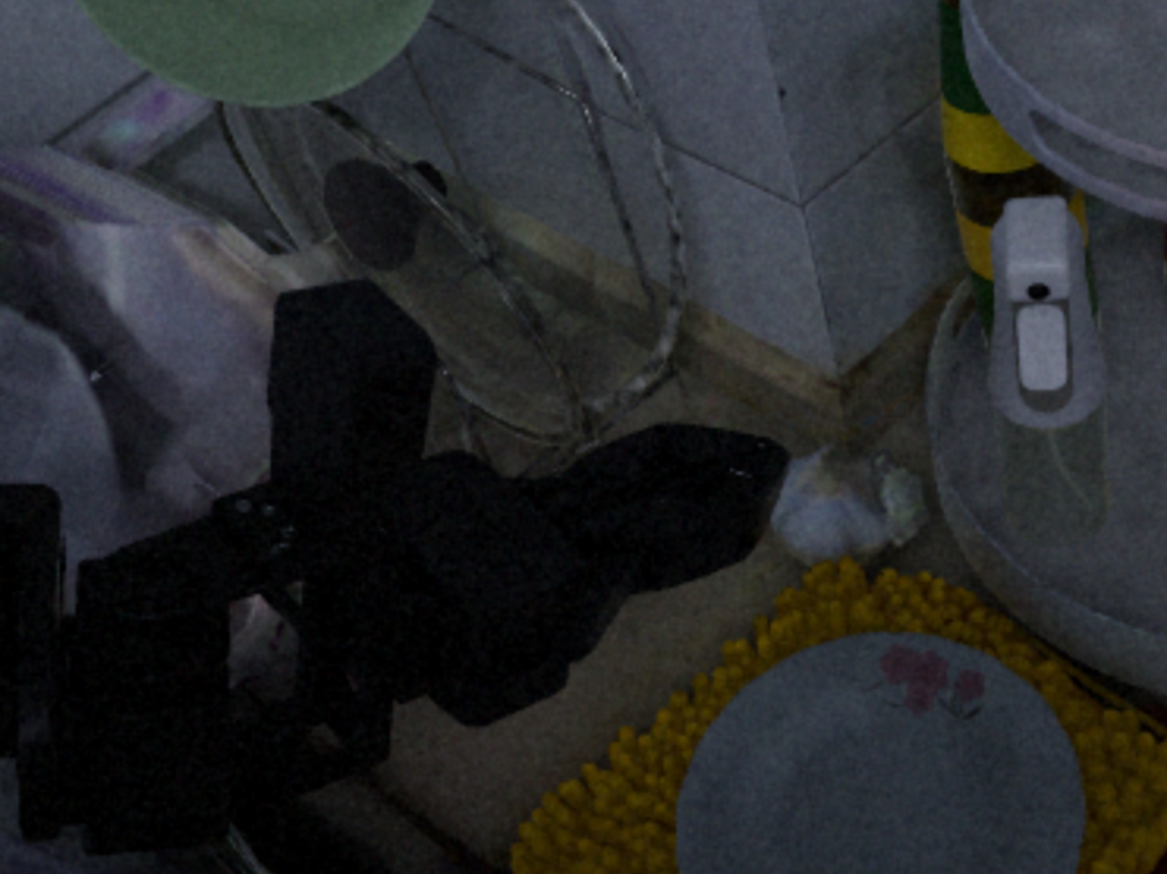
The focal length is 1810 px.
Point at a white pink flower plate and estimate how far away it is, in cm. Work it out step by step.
Position in the image: (806, 793)
Opposite edges: (676, 823), (1084, 823)
Apparent span = 1084 − 676 = 408 px
True span ≈ 17.2 cm
Distance = focal length × true span ÷ apparent span = 1810 × 17.2 ÷ 408 = 76.3 cm
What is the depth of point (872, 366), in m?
0.901
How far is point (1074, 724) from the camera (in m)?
0.778
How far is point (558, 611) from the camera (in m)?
0.608
